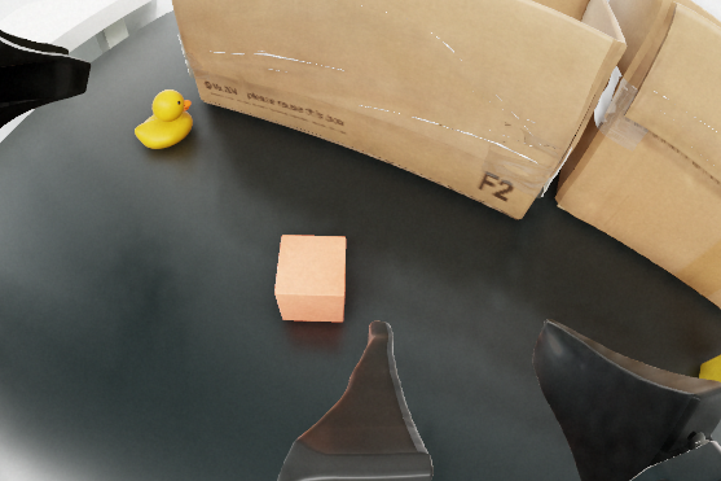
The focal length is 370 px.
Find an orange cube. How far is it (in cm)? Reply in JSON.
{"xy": [304, 283], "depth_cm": 18.2}
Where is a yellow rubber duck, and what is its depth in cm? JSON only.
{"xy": [158, 130], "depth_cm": 26.9}
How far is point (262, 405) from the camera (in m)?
0.187
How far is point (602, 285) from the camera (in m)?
0.228
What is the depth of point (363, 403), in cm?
7.1
